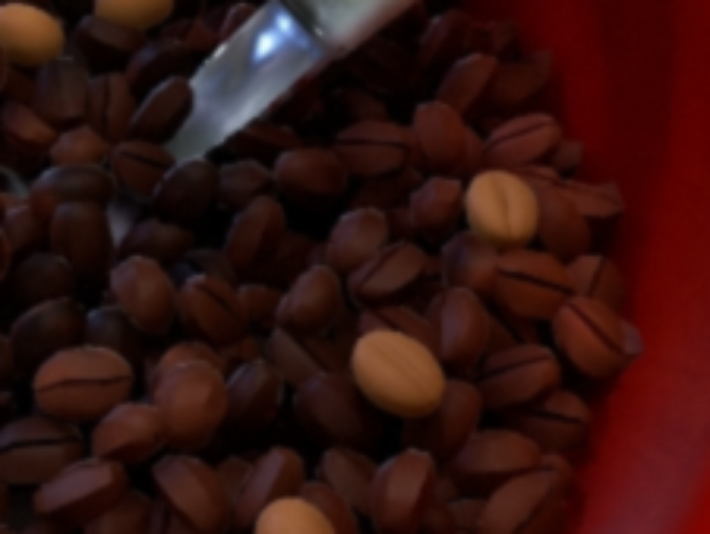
**Quick one: depth of the point at <175, 248>? A rough figure will do. Tell me briefly.**
It's 15 cm away.

**Between the point at <323, 368> and the point at <20, 320>, how far is it? A rough figure will do. Tell me briefly.**
It's about 3 cm.

**How far apart, point to point, are the point at <26, 232> and the point at <582, 330>? A rough figure will do. Tell me briefly.**
It's about 6 cm.

**what is distance of the point at <137, 364> to the camera
A rough figure will do. Tell me briefly.**
About 14 cm.

**Estimate depth: the point at <20, 320>. A rough figure will do. Tell me briefly.**
I'd estimate 14 cm.

